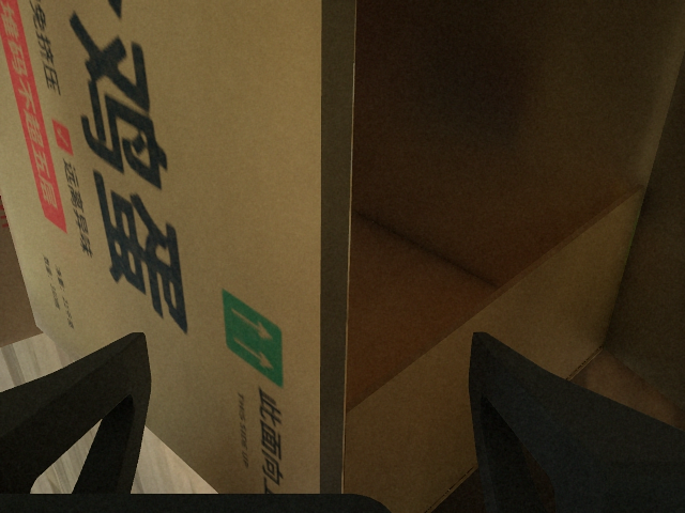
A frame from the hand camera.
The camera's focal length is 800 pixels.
Q1. Measure the straight-line distance from the spot at <86, 119> to the spot at <230, 408>. I need it in millimeters. Digits only.
A1. 175

Q2. I'm wondering how far the spot at <326, 309> is from the spot at <498, 405>. I need it in millimeters. Digits only.
A2. 37

Q3. Looking at this photo, what's the depth of the spot at <478, 431>? I need it in millimeters. Digits only.
A3. 163

Q4. How far from the camera would you say the spot at <230, 408> is? I need it in millimeters. Digits only.
A4. 449

Q5. the spot at <326, 309> or the spot at <24, 253> nearer to camera
A5. spot at <326, 309>

Q6. is the spot at <86, 119> more distant from the lens than the spot at <437, 153>
A6. no

Q7. Guess how far the spot at <498, 405> is from the lens. I need it in millimeters. Digits only.
A7. 146

